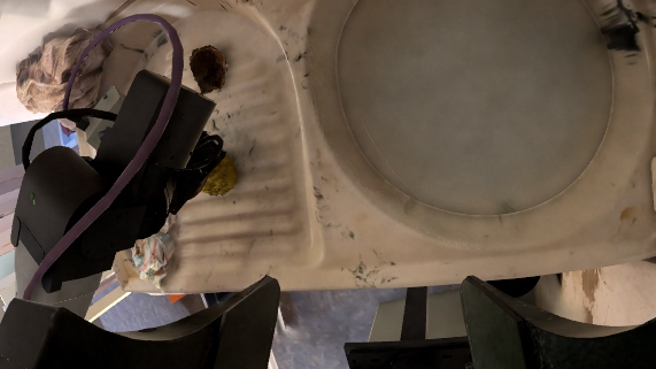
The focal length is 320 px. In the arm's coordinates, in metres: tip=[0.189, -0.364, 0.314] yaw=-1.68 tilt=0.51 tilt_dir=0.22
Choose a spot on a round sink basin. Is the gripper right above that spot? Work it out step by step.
Round sink basin: pixel (402, 231)
Going straight down, the gripper lands at: (408, 167)
Gap right in the picture ≈ -0.002 m
Gap up in the picture ≈ -0.075 m
Picture right, in the arm's axes = (cos(yaw), sin(yaw)) = (cos(-1.68), sin(-1.68)) = (-0.109, -0.994)
Picture up, in the arm's axes = (-sin(yaw), cos(yaw)) = (0.994, -0.109)
Move = gap right × picture right + gap up × picture up = -0.002 × (-0.109, -0.994) + (-0.075) × (0.994, -0.109) = (-0.074, 0.010) m
Goal = tip + move = (0.189, -0.364) + (-0.074, 0.010) = (0.115, -0.354) m
Length of the move = √((-0.074)² + 0.010²) = 0.075 m
Lined up (within 0.02 m)? 0.075 ≥ 0.02, so no
